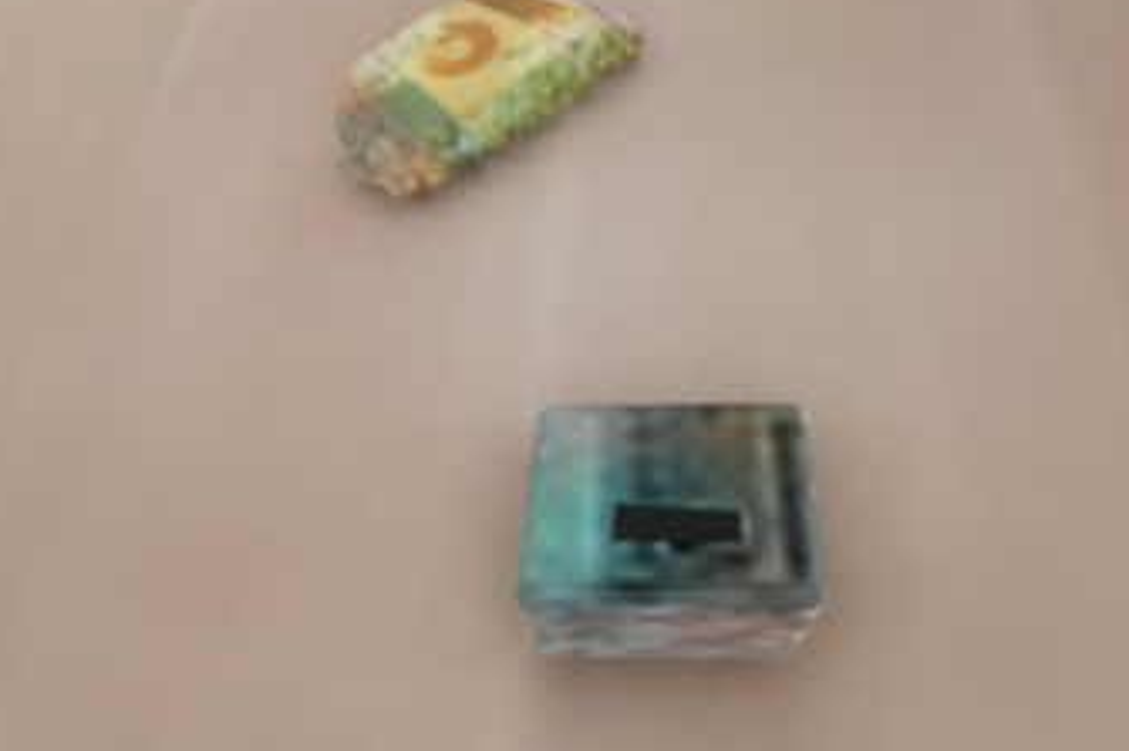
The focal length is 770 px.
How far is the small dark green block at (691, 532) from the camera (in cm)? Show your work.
Physical size ~ 3.2 cm
Opposite edges: (523, 532), (818, 532)
Size in the image = 818 - 523 = 295 px
Distance = focal length * physical size / size in the image = 770 * 3.2 / 295 = 8.4 cm
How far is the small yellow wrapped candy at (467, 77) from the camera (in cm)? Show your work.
Physical size ~ 5.9 cm
Opposite edges: (343, 155), (592, 0)
Size in the image = sqrt((592 - 343)**2 + (155 - 0)**2) = 293 px
Distance = focal length * physical size / size in the image = 770 * 5.9 / 293 = 15.5 cm
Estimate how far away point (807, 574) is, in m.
0.08
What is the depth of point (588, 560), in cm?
8.5
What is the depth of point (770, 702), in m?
0.10
